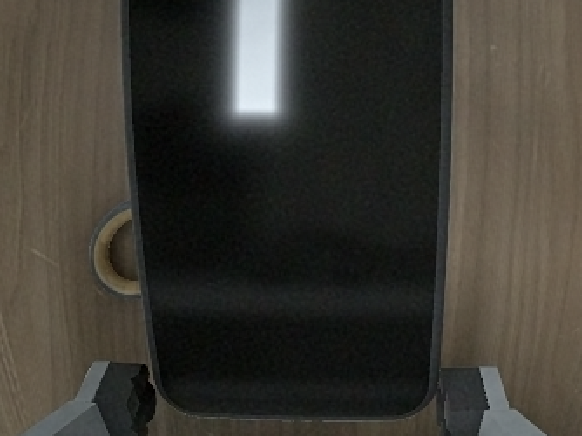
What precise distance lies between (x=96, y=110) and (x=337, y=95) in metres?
0.14

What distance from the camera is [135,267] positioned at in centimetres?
24.3

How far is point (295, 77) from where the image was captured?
0.12m

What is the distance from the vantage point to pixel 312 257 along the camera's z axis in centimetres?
13.0

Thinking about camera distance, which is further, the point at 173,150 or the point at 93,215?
the point at 93,215

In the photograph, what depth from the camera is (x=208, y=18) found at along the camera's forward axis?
11.9 centimetres

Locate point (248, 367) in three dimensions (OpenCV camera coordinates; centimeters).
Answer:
(-1.1, 3.7, 13.9)

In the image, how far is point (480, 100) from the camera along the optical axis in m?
0.21

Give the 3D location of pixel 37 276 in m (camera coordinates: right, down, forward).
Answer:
(-0.120, 0.027, 0.249)

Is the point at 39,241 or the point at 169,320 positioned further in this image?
the point at 39,241

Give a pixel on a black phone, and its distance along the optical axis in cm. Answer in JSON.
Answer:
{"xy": [258, 145], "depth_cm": 12.5}

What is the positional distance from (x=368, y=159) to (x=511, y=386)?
170 mm

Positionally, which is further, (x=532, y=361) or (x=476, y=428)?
(x=532, y=361)

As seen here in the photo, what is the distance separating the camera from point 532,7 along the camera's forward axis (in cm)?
20.0

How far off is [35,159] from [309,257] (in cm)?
16.2

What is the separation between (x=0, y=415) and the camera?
0.27 metres

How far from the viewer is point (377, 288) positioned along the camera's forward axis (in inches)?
5.15

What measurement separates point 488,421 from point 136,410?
0.285ft
